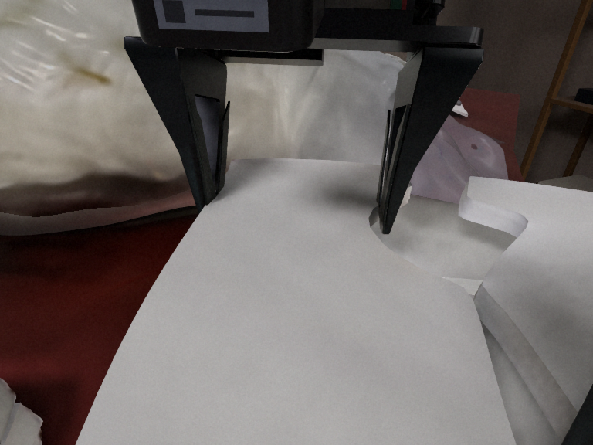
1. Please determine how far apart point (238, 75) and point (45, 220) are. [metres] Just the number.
0.174
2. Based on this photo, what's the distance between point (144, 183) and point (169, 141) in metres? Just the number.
0.039
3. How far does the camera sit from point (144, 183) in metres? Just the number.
0.287
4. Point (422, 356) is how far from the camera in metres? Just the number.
0.112
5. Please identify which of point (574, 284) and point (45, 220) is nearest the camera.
point (574, 284)
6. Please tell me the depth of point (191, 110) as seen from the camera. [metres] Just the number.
0.159
